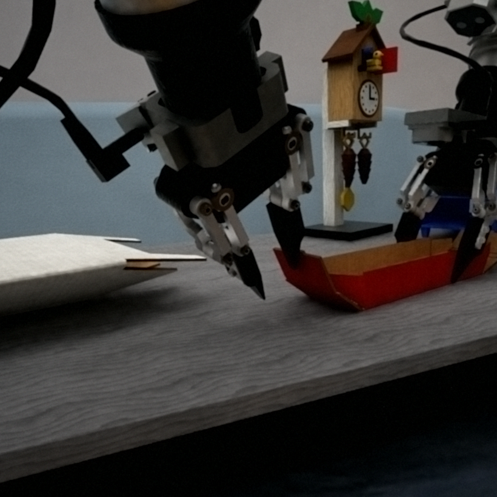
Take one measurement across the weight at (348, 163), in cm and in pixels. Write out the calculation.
Real span: about 7.4 cm
Opposite edges: (348, 132), (348, 186)
Span in pixels = 186 - 132 = 54 px
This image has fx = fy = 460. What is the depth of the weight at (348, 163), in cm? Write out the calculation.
Depth = focal length * real span / span in pixels = 460 * 7.4 / 54 = 63.0 cm
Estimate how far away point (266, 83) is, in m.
0.215
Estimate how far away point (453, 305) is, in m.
0.356
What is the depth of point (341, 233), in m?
0.654
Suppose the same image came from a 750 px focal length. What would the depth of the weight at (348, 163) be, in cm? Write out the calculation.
Depth = focal length * real span / span in pixels = 750 * 7.4 / 54 = 102.8 cm
